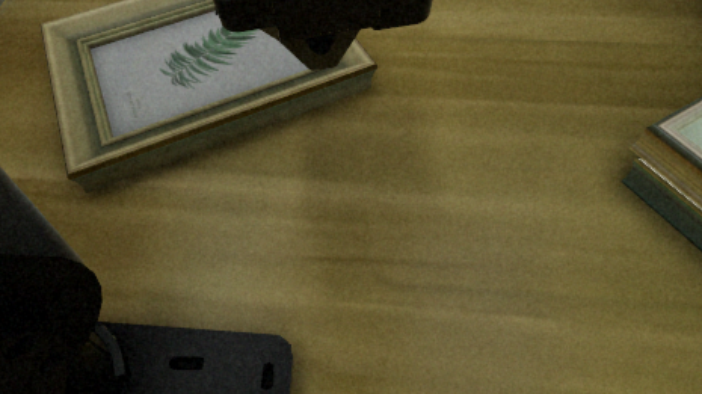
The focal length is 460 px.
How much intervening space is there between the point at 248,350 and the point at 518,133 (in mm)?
199

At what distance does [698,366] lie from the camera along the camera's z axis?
226 millimetres

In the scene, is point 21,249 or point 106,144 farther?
point 106,144

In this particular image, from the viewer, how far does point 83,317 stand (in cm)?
11.8

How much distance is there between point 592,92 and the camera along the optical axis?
1.015 feet

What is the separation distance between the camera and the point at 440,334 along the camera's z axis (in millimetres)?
226

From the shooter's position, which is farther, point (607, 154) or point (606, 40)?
point (606, 40)

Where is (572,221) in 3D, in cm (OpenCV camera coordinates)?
(11.5, 1.2, 26.1)

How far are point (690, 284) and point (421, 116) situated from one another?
157 millimetres

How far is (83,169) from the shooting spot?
23.7 cm

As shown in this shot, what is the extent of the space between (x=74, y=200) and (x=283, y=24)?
7.52 inches

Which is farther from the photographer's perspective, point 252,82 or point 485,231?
point 252,82

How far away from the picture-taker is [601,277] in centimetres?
24.5

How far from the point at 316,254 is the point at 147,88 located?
0.522 feet

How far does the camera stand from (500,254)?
24.9 cm

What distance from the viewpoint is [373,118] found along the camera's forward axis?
0.292 meters

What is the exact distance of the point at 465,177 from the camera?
0.272 metres

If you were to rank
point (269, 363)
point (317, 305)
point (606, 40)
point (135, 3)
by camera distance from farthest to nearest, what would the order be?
point (606, 40) → point (135, 3) → point (317, 305) → point (269, 363)

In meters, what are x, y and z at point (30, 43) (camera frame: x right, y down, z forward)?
(-0.241, -0.116, 0.317)

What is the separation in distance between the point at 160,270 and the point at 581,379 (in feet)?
0.665

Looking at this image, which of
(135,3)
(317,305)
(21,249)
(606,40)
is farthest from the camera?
(606,40)

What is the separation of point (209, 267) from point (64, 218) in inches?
3.59

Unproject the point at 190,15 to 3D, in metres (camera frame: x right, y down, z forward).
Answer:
(-0.119, -0.134, 0.322)
